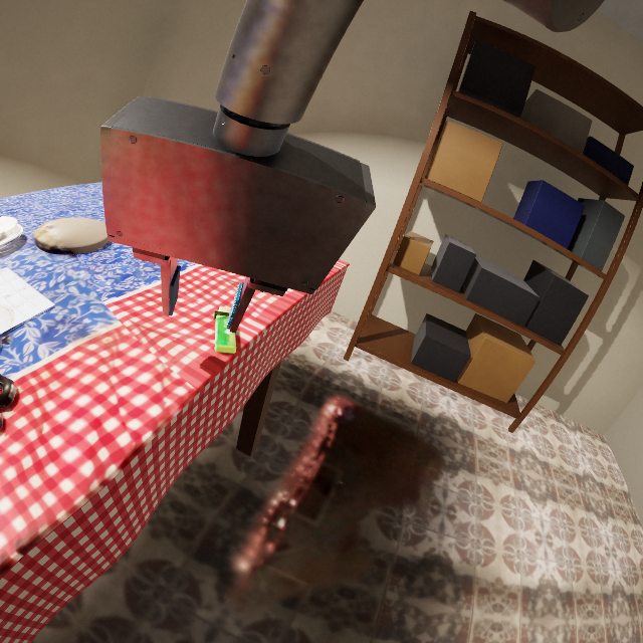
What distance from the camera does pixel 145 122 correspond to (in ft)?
0.389

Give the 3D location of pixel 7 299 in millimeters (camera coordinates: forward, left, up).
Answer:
(253, 375, 26)

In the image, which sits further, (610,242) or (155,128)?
(610,242)

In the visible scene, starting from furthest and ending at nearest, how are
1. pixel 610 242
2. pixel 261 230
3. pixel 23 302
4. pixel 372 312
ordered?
1. pixel 372 312
2. pixel 610 242
3. pixel 23 302
4. pixel 261 230

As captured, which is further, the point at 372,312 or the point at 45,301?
the point at 372,312

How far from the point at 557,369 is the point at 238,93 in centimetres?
168.0

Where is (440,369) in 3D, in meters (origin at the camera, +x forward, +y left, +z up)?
(1.522, -0.595, -0.238)

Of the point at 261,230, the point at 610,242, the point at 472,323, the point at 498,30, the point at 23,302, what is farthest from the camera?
the point at 472,323

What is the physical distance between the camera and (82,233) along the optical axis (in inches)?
16.88

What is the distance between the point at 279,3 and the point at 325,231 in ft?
0.380

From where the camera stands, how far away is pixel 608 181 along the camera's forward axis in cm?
92.7

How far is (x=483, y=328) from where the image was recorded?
1.504 m

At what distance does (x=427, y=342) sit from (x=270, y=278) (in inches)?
55.30

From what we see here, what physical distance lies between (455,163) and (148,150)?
1.334 meters

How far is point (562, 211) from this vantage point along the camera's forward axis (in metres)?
1.109

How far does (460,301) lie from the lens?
1339mm

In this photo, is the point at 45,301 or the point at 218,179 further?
the point at 45,301

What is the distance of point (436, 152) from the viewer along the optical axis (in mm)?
1155

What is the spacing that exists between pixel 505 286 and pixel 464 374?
493 mm

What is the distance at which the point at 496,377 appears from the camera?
145.7cm

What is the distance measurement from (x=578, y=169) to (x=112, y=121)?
172.6 cm

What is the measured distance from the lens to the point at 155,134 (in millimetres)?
117

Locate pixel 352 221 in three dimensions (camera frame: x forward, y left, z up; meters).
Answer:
(0.162, -0.016, 0.052)
